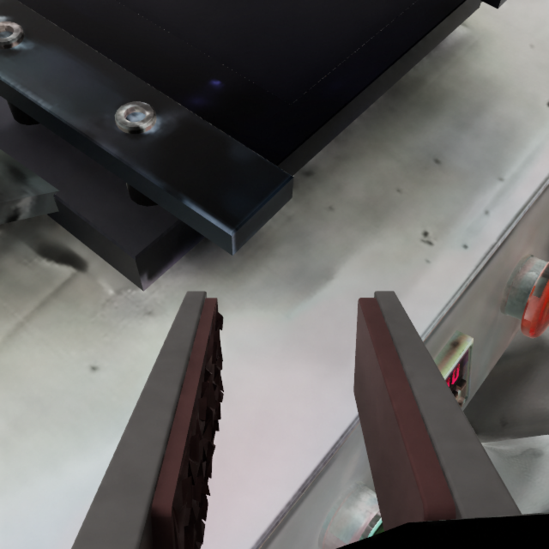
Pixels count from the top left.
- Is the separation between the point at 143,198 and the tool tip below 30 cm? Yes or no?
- Yes.
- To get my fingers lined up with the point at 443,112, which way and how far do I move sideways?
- Right 7.5 cm.
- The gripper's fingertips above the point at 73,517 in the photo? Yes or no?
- Yes.
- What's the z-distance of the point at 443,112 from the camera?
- 29.8 cm.
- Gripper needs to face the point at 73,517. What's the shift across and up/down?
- Left 6.4 cm and down 8.5 cm.
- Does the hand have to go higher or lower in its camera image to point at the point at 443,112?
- Up.
